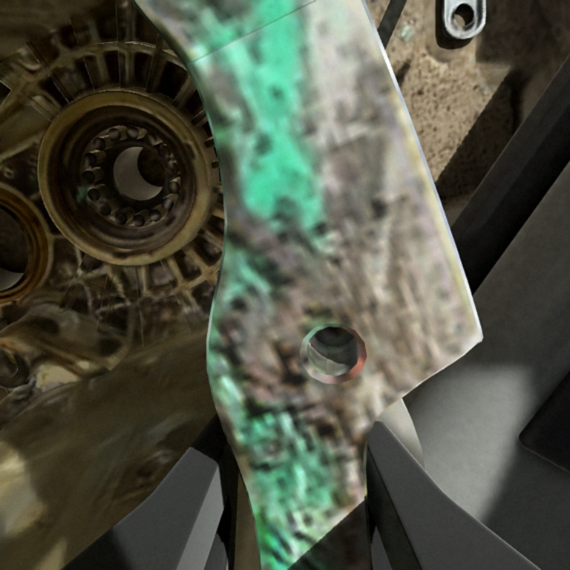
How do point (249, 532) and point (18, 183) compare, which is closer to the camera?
point (249, 532)
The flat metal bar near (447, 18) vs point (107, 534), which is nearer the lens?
point (107, 534)
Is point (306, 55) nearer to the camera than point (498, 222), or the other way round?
point (306, 55)
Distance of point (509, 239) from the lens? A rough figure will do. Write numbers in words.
thirty-eight centimetres
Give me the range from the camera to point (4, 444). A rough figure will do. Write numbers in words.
thirty-five centimetres
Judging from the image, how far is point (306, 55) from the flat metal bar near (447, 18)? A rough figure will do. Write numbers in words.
forty-three centimetres
